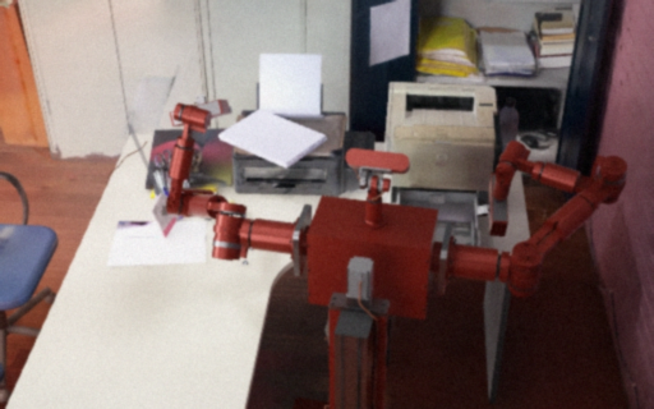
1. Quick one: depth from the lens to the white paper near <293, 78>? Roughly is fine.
Along the camera's viewing axis, the white paper near <293, 78> is 11 feet out.
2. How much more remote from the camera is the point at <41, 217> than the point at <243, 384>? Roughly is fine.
Along the viewing axis, the point at <41, 217> lies beyond the point at <243, 384> by 6 feet.
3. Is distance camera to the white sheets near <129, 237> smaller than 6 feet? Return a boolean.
False
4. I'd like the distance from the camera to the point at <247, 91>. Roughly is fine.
The camera sees the point at <247, 91> at a depth of 15 feet.
